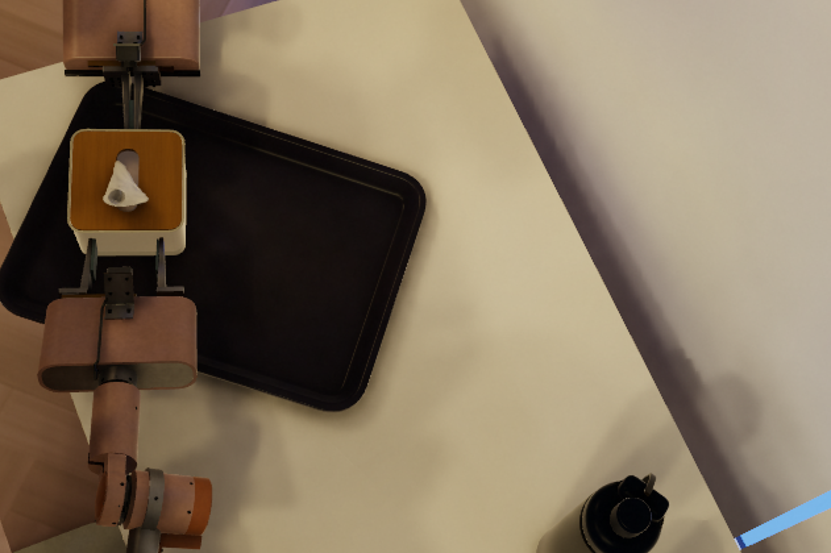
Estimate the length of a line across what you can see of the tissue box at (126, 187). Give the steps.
Physical size ≈ 13.7 cm
Edges: (126, 129), (126, 255)
Size in pixels = 255 − 129 = 126 px
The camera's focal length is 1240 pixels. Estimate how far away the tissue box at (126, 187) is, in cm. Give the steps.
Depth = focal length × physical size ÷ size in pixels = 1240 × 13.7 ÷ 126 = 134.8 cm
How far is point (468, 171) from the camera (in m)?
1.490
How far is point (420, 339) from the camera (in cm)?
140.0
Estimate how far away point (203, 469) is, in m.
1.303
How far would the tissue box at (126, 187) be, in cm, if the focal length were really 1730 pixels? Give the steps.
Depth = focal length × physical size ÷ size in pixels = 1730 × 13.7 ÷ 126 = 188.1 cm
